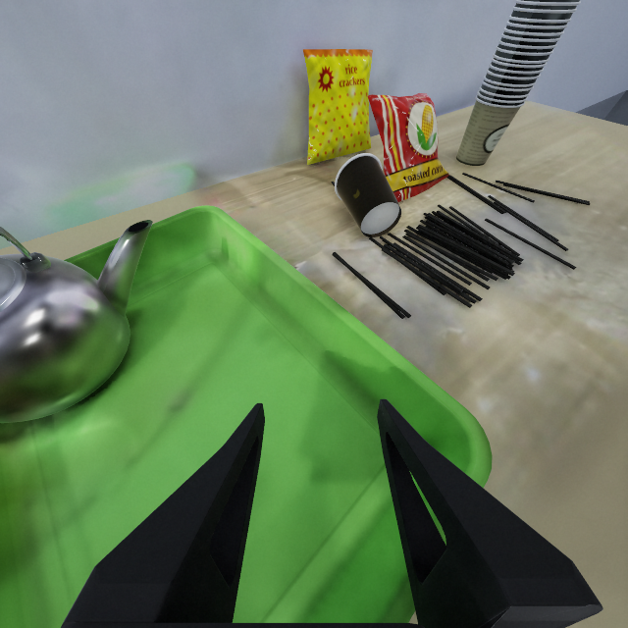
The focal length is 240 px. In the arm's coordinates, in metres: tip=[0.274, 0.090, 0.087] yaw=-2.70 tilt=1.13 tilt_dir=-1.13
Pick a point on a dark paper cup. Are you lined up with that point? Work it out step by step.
Dark paper cup: pixel (359, 173)
Going straight down, the gripper lands at: (318, 432)
Error right in the picture ≈ 0.053 m
Error up in the picture ≈ 0.290 m
Picture right, in the arm's axes = (cos(yaw), sin(yaw)) = (cos(-2.70), sin(-2.70)) = (-0.904, -0.427)
Picture up, in the arm's axes = (-sin(yaw), cos(yaw)) = (0.427, -0.904)
Move = error right × picture right + error up × picture up = 0.053 × (-0.904, -0.427) + 0.290 × (0.427, -0.904) = (0.076, -0.285) m
New position = tip + move = (0.274, 0.090) + (0.076, -0.285) = (0.350, -0.195) m
Length of the move = √(0.076² + (-0.285)²) = 0.295 m
Lined up (within 0.02 m)? 0.295 ≥ 0.02, so no
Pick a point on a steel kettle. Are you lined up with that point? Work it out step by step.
Steel kettle: pixel (38, 376)
Going straight down, the gripper lands at: (318, 432)
Error right in the picture ≈ -0.181 m
Error up in the picture ≈ 0.025 m
Picture right, in the arm's axes = (cos(yaw), sin(yaw)) = (cos(-2.70), sin(-2.70)) = (-0.904, -0.427)
Picture up, in the arm's axes = (-sin(yaw), cos(yaw)) = (0.427, -0.904)
Move = error right × picture right + error up × picture up = -0.181 × (-0.904, -0.427) + 0.025 × (0.427, -0.904) = (0.174, 0.055) m
New position = tip + move = (0.274, 0.090) + (0.174, 0.055) = (0.448, 0.145) m
Length of the move = √(0.174² + 0.055²) = 0.182 m
Lined up (within 0.02 m)? 0.182 ≥ 0.02, so no
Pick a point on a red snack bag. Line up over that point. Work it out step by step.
Red snack bag: pixel (405, 137)
Going straight down, the gripper lands at: (318, 432)
Error right in the picture ≈ 0.128 m
Error up in the picture ≈ 0.375 m
Picture right, in the arm's axes = (cos(yaw), sin(yaw)) = (cos(-2.70), sin(-2.70)) = (-0.904, -0.427)
Picture up, in the arm's axes = (-sin(yaw), cos(yaw)) = (0.427, -0.904)
Move = error right × picture right + error up × picture up = 0.128 × (-0.904, -0.427) + 0.375 × (0.427, -0.904) = (0.044, -0.394) m
New position = tip + move = (0.274, 0.090) + (0.044, -0.394) = (0.318, -0.304) m
Length of the move = √(0.044² + (-0.394)²) = 0.396 m
Already lined up (within 0.02 m)? 0.396 ≥ 0.02, so no
